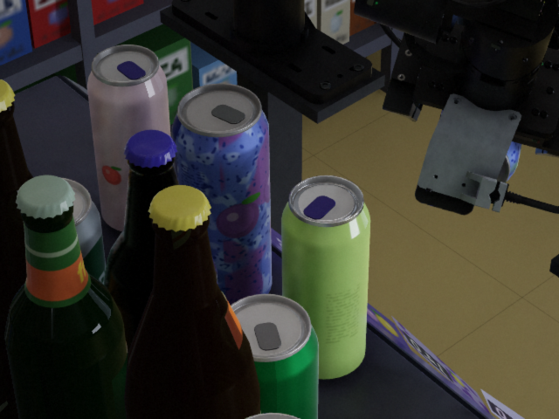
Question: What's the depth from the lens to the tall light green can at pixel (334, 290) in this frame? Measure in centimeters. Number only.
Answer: 98.6

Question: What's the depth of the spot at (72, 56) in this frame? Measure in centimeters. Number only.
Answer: 277.9

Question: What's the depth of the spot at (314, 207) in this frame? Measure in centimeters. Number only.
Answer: 96.9

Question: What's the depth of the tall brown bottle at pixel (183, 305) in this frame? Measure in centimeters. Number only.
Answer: 77.8

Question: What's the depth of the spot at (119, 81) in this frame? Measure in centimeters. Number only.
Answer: 107.8

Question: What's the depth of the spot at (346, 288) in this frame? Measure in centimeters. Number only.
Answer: 98.8

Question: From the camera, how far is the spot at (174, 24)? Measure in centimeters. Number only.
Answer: 137.3

